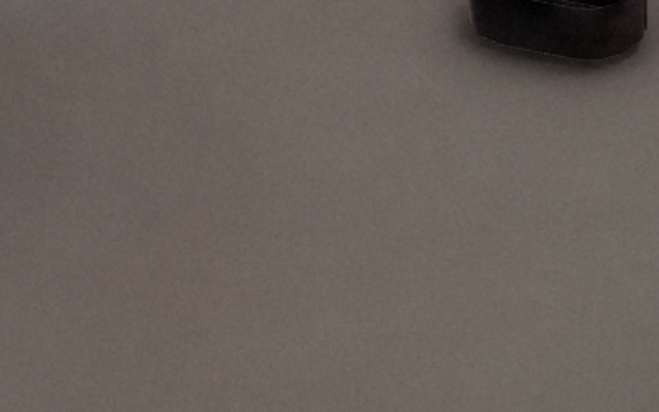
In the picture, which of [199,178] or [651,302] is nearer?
[651,302]

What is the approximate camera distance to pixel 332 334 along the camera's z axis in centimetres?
32.2

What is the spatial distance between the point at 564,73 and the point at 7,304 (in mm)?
85

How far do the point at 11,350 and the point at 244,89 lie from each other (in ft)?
0.20

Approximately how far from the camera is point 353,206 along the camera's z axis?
344mm

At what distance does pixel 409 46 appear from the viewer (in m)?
0.37

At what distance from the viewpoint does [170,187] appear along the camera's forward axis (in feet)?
1.15

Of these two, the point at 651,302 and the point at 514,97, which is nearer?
the point at 651,302

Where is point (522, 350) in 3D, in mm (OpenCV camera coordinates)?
(23, 17, 316)

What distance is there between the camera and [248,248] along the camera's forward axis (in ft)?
1.11

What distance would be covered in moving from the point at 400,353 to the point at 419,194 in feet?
0.11

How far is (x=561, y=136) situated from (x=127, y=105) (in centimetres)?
6.1

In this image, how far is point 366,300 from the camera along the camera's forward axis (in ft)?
1.07

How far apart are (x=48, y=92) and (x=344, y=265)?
62mm

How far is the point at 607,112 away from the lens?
356mm

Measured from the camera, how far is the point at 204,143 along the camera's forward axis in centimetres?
35.9

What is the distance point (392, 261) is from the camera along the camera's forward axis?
0.33 metres

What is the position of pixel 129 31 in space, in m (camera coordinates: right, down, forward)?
(-0.029, -0.025, 0.385)

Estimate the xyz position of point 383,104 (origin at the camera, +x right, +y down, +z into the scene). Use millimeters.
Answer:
(7, -14, 363)
